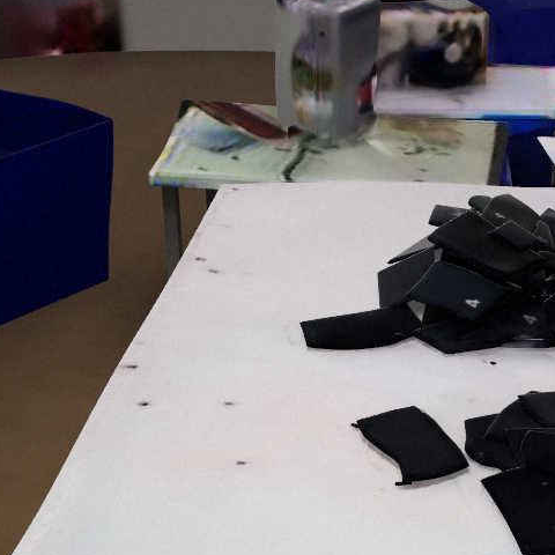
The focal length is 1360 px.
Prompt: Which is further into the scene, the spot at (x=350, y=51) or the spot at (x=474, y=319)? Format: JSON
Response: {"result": "spot at (x=350, y=51)"}

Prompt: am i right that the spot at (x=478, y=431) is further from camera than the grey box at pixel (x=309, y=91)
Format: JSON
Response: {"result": false}

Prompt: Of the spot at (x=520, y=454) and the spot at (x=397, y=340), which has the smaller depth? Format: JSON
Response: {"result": "spot at (x=520, y=454)"}

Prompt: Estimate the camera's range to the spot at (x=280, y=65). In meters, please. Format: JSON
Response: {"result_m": 3.85}

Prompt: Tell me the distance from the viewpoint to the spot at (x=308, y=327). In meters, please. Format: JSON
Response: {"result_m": 2.74}

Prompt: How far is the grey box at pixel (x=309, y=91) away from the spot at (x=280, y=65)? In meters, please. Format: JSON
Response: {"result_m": 0.17}

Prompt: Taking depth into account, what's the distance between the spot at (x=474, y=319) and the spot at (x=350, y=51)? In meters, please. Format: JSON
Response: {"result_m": 1.21}

